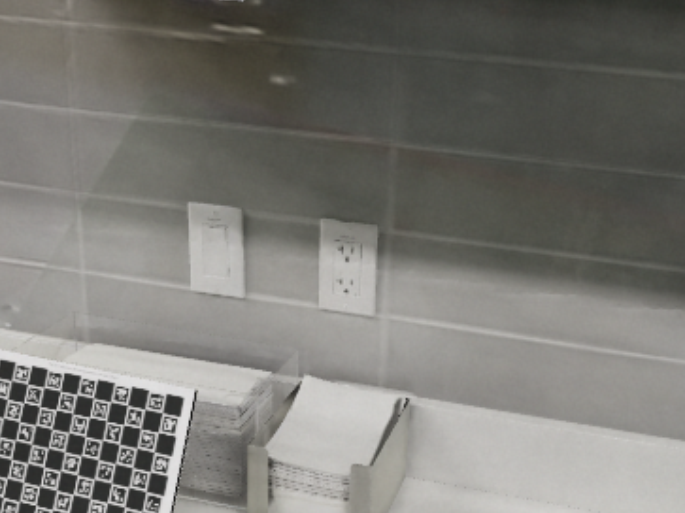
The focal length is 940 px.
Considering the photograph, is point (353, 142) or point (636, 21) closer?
point (636, 21)

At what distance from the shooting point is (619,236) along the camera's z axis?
1017 millimetres

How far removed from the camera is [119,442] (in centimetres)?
100.3

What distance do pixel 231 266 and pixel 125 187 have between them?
0.16 meters

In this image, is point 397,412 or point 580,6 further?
point 397,412

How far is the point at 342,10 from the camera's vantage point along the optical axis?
1.04 metres

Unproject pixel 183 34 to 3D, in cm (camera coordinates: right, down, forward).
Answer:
(-18.0, -25.4, 110.8)

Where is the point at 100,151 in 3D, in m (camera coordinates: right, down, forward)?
(-0.294, -0.128, 1.191)

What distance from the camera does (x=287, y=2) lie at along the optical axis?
41.62 inches

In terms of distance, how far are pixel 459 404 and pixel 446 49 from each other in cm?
42.4

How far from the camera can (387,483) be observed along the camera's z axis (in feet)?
3.53

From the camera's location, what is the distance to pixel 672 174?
0.98 meters

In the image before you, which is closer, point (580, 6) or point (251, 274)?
point (580, 6)

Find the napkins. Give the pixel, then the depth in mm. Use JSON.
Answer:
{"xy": [344, 440], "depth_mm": 1076}

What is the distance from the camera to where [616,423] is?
108.5 cm

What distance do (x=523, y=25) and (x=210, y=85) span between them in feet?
1.22

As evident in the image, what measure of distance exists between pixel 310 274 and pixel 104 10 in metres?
0.39

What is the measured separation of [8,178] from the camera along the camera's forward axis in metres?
1.25
